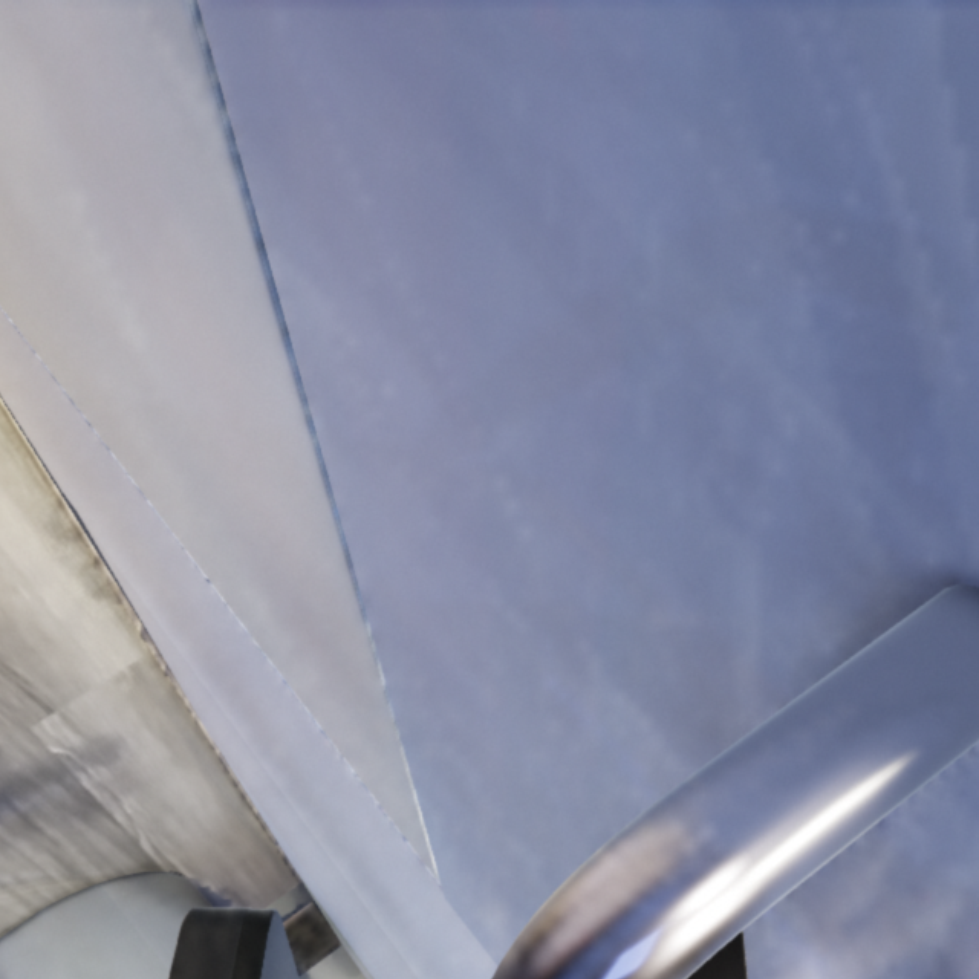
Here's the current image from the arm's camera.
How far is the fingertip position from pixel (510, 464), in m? 0.040 metres
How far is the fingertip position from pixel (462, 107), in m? 0.065 metres
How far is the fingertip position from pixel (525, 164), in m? 0.063 metres
